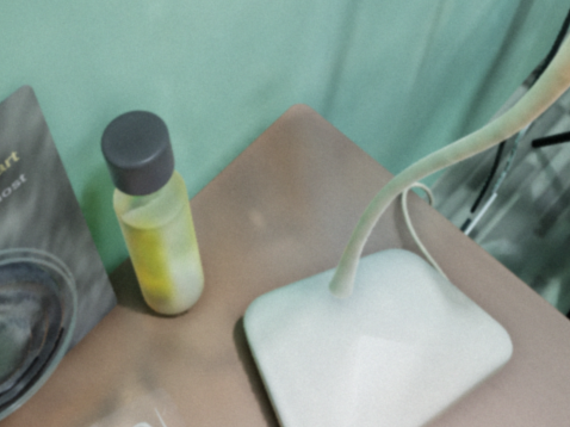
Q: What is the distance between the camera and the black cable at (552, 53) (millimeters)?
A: 474
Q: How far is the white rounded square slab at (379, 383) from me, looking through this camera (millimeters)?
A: 400
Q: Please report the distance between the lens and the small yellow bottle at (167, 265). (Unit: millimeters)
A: 393
